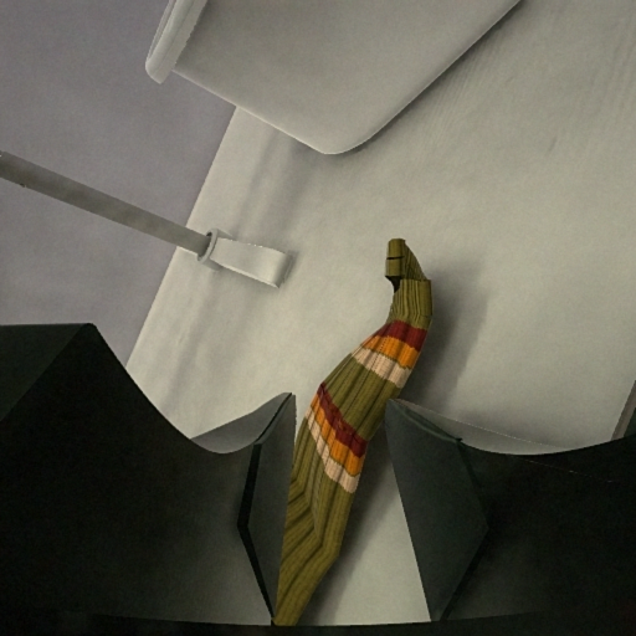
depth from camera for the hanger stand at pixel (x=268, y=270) 29.9 centimetres.
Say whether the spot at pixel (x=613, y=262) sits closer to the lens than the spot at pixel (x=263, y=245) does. Yes.
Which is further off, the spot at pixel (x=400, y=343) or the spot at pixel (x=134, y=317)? The spot at pixel (x=134, y=317).
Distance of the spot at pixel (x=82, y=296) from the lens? 62.9 centimetres.
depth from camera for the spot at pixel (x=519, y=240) 15.0 centimetres.
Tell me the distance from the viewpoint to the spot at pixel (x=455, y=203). 18.4 centimetres.
